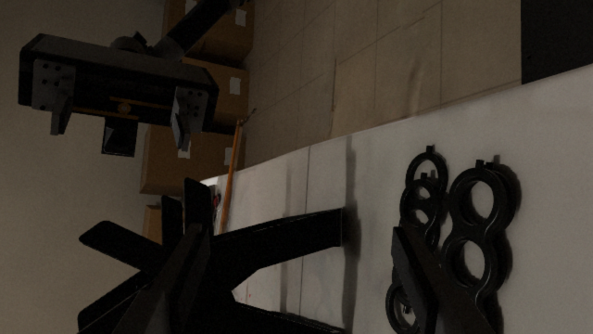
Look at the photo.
the feather duster at column 231, row 173 observed depth ... 110.3 cm
pixel column 458, row 328 z-depth ... 10.2 cm
pixel column 178, row 327–pixel column 288, row 239 distance ... 43.3 cm
depth reading for pixel column 405, row 182 ... 48.0 cm
